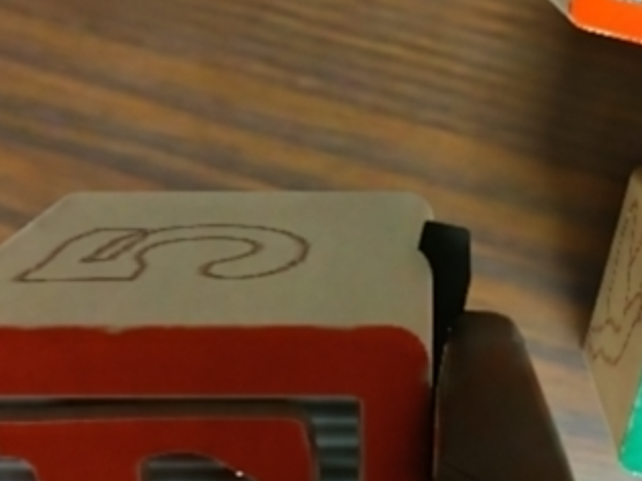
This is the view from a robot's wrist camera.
* **the point at 543,145 z-depth (centimeters):** 14.4
* **range to the point at 64,212 (centimeters):** 8.3
* **the point at 426,227 vs the point at 585,467 farther:** point at 585,467
* **Distance (the point at 198,60, the point at 426,227) (centimeters):** 7.9
